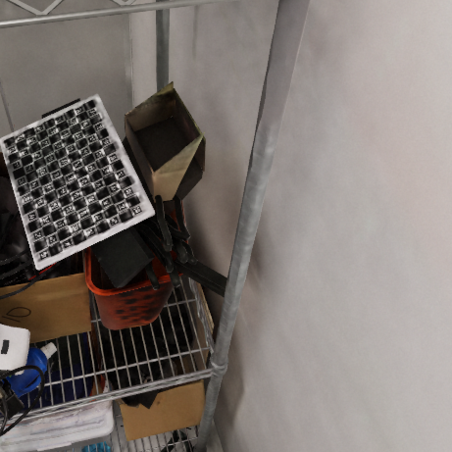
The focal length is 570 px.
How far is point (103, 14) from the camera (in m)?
0.421
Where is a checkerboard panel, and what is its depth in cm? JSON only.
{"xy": [64, 212], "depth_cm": 90.5}
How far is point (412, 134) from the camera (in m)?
0.481
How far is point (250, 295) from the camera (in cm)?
105.2
